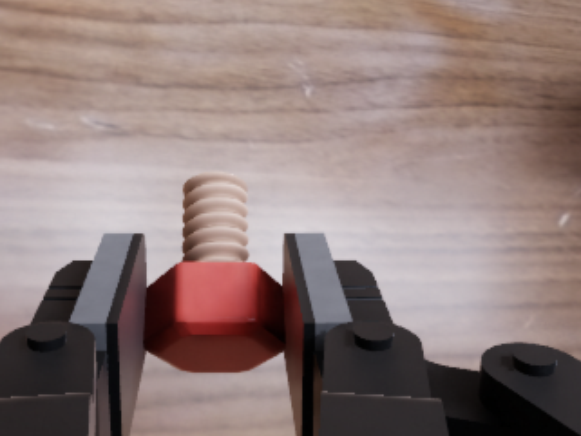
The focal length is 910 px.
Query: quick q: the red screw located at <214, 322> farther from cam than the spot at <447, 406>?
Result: yep
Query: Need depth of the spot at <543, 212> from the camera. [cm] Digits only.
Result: 30.0
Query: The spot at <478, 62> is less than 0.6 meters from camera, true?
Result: yep
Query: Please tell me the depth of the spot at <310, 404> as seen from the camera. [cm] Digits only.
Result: 12.7
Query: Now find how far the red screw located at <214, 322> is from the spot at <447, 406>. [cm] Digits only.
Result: 4.6
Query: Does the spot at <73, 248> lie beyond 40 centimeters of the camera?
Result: nope
